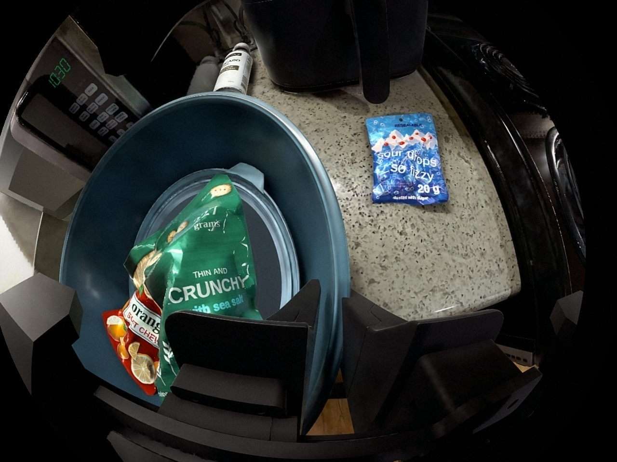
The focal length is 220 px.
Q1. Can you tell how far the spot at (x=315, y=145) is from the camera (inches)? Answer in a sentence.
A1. Seen from the camera, the spot at (x=315, y=145) lies at a depth of 10.1 inches.

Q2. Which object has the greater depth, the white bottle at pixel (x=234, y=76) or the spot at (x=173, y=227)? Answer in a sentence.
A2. Of the white bottle at pixel (x=234, y=76) and the spot at (x=173, y=227), the camera is farther from the white bottle at pixel (x=234, y=76).

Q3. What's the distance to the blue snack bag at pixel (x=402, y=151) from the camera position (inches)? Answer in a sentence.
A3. Measured from the camera, the blue snack bag at pixel (x=402, y=151) is 8.3 inches away.

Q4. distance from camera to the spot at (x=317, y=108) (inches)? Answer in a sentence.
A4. The spot at (x=317, y=108) has a depth from the camera of 10.8 inches.

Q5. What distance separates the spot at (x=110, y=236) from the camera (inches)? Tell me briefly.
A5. The depth of the spot at (x=110, y=236) is 7.7 inches.

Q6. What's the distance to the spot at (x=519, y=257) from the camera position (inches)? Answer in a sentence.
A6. The z-distance from the camera to the spot at (x=519, y=257) is 6.8 inches.

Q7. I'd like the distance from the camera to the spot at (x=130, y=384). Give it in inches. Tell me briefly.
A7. The spot at (x=130, y=384) is at a depth of 5.2 inches.

